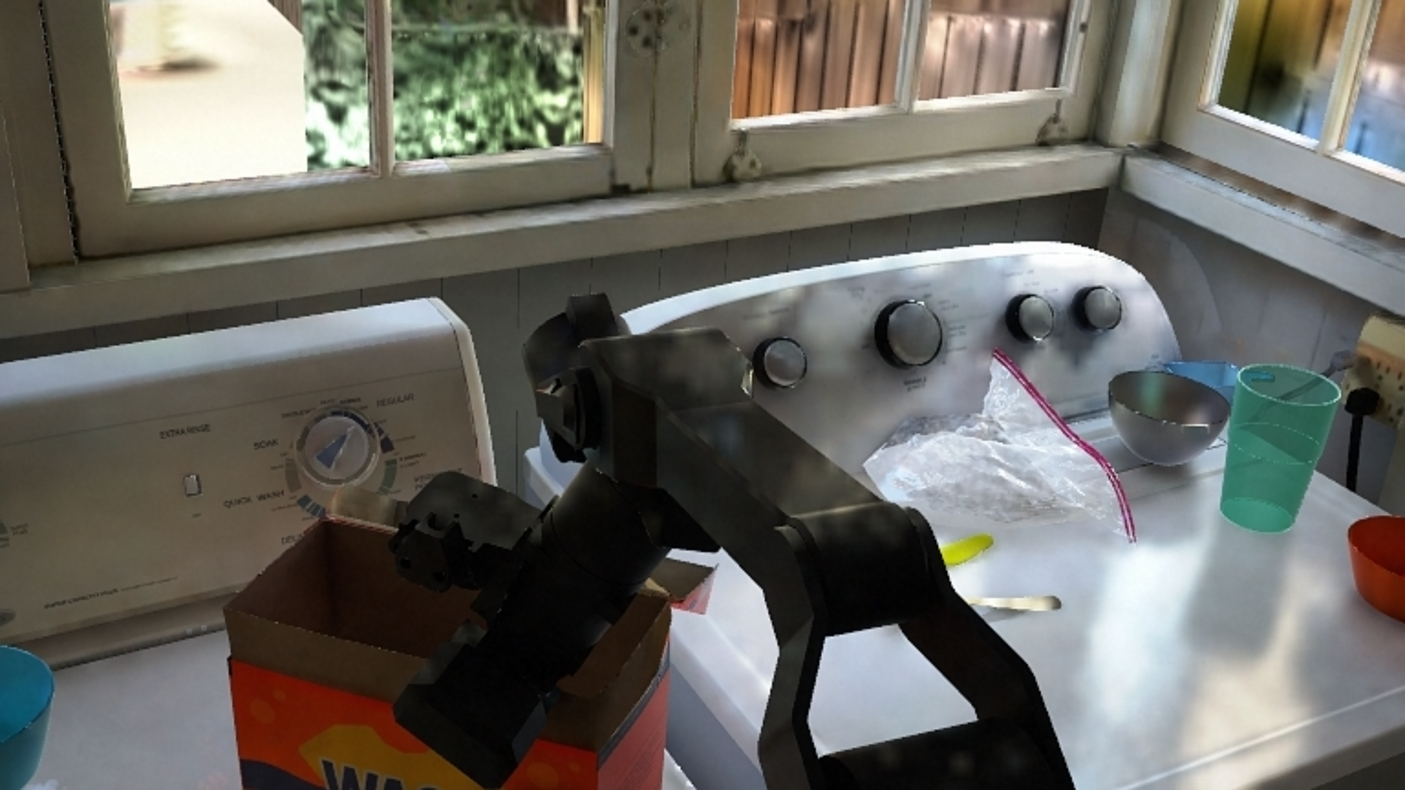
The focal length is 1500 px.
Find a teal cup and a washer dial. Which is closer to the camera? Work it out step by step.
Teal cup: at (1281, 448), depth ~ 136.7 cm
Washer dial: at (335, 445), depth ~ 122.9 cm
Depths: 122.9 < 136.7
Answer: washer dial
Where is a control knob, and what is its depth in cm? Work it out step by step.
Position in the image: (906, 326)
Endpoints: (908, 299), (908, 371)
Size in the image = 371 - 299 = 72 px
Real size ~ 7.1 cm
Distance = focal length * real size / size in the image = 1500 * 7.1 / 72 = 147.9 cm
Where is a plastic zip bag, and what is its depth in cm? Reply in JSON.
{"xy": [1008, 454], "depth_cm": 143.2}
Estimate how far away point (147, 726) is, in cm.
107.8
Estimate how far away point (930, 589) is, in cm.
47.9
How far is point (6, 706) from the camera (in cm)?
91.1
